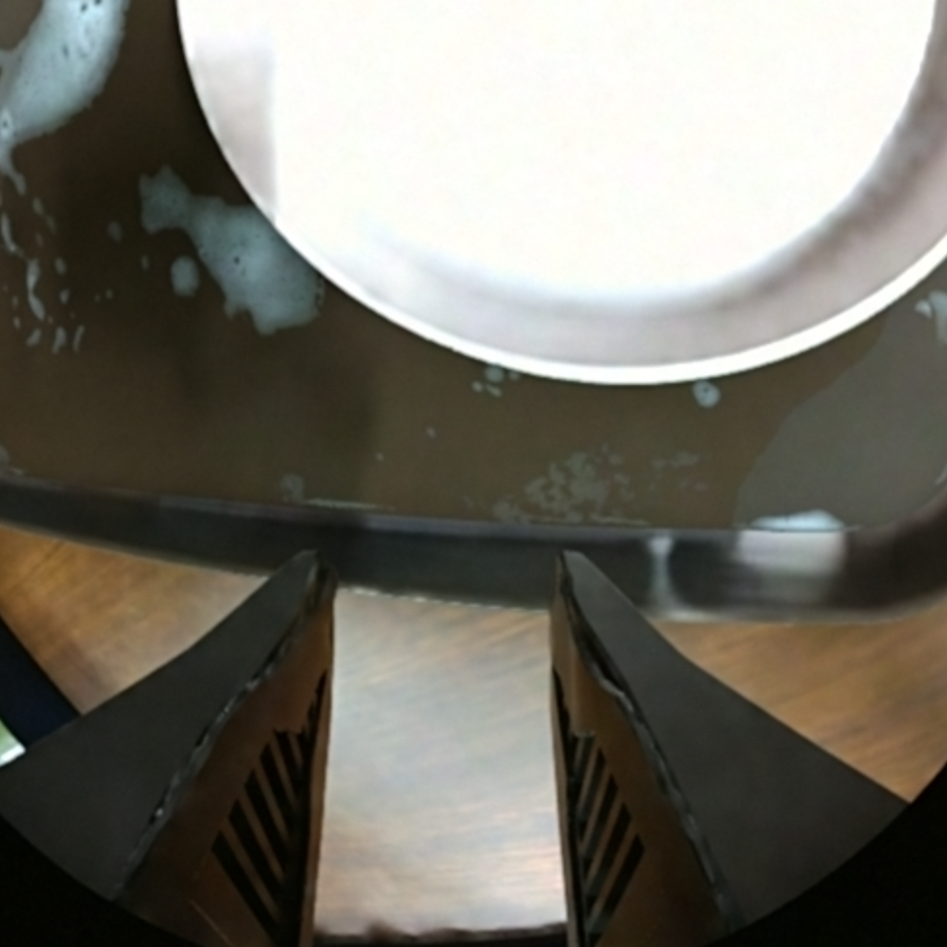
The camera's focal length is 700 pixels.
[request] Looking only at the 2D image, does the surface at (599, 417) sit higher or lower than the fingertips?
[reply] Higher.
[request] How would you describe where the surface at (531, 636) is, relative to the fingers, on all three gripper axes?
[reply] 2.6 cm to the right, 8.3 cm down and 6.4 cm forward.
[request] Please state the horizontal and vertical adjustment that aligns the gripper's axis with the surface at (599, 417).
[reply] 3.8 cm to the right and 1.1 cm down.
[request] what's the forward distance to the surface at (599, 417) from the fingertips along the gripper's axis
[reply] Approximately 7.0 cm.
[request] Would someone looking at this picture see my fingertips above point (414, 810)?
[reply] Yes.
